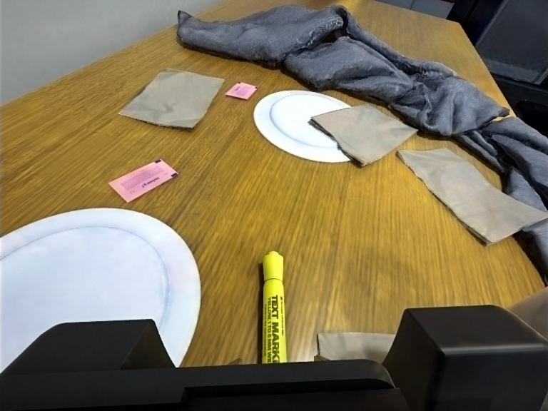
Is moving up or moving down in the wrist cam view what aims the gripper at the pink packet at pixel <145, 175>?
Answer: up
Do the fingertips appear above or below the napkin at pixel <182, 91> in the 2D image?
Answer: Below.
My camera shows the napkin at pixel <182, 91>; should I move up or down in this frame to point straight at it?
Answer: up
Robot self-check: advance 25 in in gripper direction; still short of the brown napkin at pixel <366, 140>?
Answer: No.
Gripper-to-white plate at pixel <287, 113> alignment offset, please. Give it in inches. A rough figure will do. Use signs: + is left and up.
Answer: -1, 5
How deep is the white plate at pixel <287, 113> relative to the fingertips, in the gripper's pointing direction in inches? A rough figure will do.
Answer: 12
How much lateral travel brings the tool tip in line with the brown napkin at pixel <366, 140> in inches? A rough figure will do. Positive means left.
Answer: -6
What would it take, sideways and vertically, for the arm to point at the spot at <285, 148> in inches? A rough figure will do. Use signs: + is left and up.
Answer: -1, 3
